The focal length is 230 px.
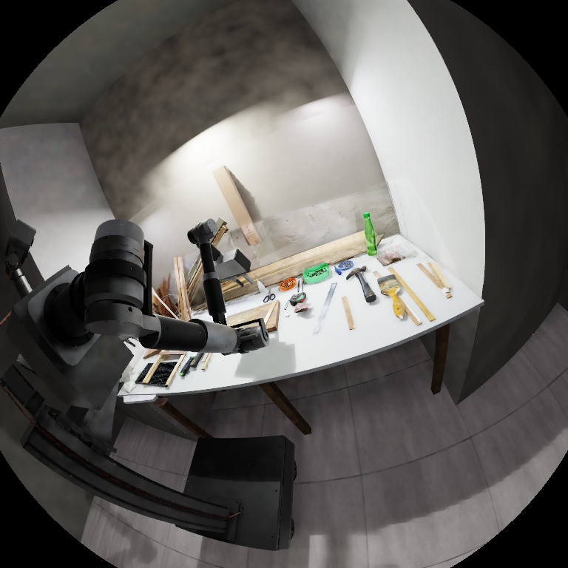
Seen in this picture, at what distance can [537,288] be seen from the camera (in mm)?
621

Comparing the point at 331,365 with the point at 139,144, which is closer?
the point at 331,365

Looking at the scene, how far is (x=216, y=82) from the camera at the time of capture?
0.846 metres

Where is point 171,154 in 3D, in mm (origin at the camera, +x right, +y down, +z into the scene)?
(-652, -747, 1053)

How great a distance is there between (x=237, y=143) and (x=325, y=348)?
106.9 centimetres

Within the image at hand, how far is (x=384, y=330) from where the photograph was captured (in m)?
0.656

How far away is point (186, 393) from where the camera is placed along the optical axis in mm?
778

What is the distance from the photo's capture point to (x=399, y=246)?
3.245 feet

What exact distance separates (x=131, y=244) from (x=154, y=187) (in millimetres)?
1194

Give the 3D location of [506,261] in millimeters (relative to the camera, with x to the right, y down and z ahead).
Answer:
(747, -76, 495)

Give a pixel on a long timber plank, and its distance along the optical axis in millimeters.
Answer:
(359, 248), 1127 millimeters

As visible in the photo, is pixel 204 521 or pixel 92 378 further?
pixel 204 521

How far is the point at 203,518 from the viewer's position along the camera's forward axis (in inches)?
17.74

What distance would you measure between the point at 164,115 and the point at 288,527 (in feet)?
6.905

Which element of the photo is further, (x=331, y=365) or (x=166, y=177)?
(x=166, y=177)

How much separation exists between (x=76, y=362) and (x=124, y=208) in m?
1.328

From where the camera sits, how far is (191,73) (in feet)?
2.655

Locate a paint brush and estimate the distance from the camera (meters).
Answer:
[392,284], 0.791 meters

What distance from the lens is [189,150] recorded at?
3.418ft
